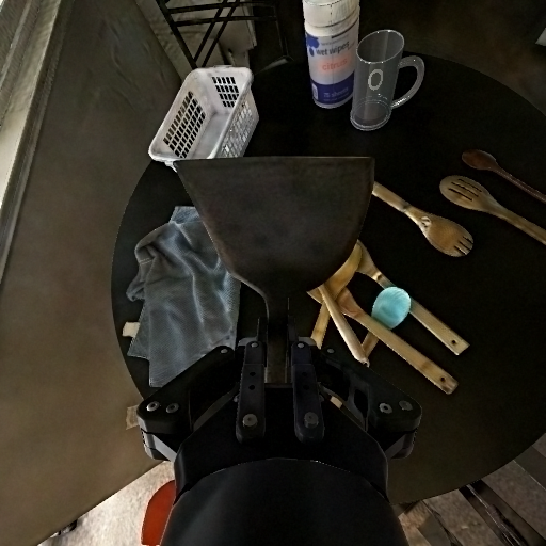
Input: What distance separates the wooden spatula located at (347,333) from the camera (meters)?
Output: Somewhere near 0.433 meters.
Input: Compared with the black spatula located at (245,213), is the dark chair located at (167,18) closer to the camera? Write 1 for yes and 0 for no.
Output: 0
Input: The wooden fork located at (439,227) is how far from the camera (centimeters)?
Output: Somewhere near 47.1 centimeters.
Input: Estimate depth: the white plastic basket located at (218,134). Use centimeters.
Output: Close to 70.3 centimeters.
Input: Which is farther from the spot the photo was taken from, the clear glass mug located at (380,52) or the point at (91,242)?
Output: Looks like the point at (91,242).
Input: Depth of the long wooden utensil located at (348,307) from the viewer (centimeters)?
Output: Depth: 46.9 centimeters.
